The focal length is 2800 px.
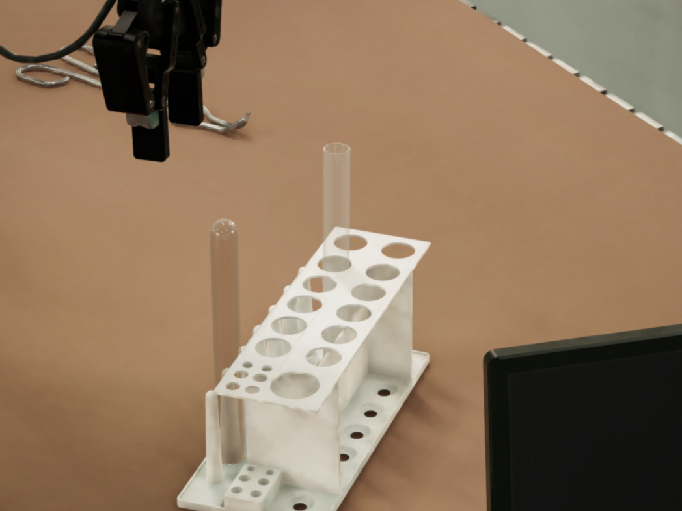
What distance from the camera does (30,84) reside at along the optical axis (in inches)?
92.39

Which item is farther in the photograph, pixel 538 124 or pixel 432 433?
pixel 538 124

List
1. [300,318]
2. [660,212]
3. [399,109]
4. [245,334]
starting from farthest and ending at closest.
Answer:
[399,109] > [660,212] > [245,334] > [300,318]

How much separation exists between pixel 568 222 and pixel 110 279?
0.352 meters

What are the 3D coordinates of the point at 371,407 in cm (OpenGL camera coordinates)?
(2.1, -10.3, -190.6)

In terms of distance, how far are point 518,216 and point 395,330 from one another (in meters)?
0.260

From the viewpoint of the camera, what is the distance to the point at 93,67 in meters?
2.374

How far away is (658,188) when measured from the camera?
2.178 metres

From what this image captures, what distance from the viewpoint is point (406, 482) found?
1832 mm

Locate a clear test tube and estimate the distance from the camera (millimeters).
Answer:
(338, 203), 1860 millimeters

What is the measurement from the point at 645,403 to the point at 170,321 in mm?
885

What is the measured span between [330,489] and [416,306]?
25.1 cm

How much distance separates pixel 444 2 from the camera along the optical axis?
8.138 ft

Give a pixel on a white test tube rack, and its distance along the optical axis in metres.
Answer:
[315,425], 1.791 metres

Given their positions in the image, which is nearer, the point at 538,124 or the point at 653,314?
the point at 653,314

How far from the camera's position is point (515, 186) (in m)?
2.183

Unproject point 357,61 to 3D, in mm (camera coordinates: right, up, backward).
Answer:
(14, 165, -2379)

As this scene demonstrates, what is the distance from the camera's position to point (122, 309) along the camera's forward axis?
79.80 inches

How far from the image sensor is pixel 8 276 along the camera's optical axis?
2.070 metres
